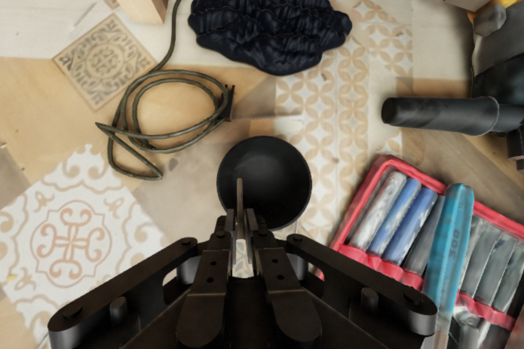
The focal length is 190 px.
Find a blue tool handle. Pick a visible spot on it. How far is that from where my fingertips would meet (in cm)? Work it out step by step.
Where the fingertips would meet: at (240, 225), depth: about 14.8 cm
Blue tool handle: at (413, 227), depth: about 22.3 cm
Ahead = object depth - fingertip depth = 22.3 - 14.8 = 7.5 cm
Right of the fingertips: about 19.8 cm
Down from the fingertips: about 2.9 cm
Total distance = sqrt(ahead^2 + right^2 + down^2) = sqrt(7.5^2 + 19.8^2 + 2.9^2) = 21.4 cm
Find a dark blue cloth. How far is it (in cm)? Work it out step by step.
Pixel: (304, 33)
Edge pixels: (196, 38), (352, 25)
Span in pixels = sqrt((352 - 196)^2 + (38 - 25)^2) = 157 px
True span: about 21.5 cm
Distance from the camera = focal length * true span / span in pixels = 190 * 21.5 / 157 = 26.0 cm
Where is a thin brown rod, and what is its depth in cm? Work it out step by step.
Pixel: (240, 224)
Edge pixels: (240, 178), (240, 241)
Span in pixels = 241 - 178 = 63 px
True span: about 5.6 cm
Distance from the camera = focal length * true span / span in pixels = 190 * 5.6 / 63 = 16.9 cm
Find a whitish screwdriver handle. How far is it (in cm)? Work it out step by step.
Pixel: (387, 197)
Edge pixels: (357, 247), (400, 173)
Span in pixels = sqrt((400 - 357)^2 + (247 - 173)^2) = 86 px
True span: about 10.1 cm
Distance from the camera = focal length * true span / span in pixels = 190 * 10.1 / 86 = 22.3 cm
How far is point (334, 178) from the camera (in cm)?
24.9
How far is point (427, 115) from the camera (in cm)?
22.1
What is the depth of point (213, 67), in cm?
27.6
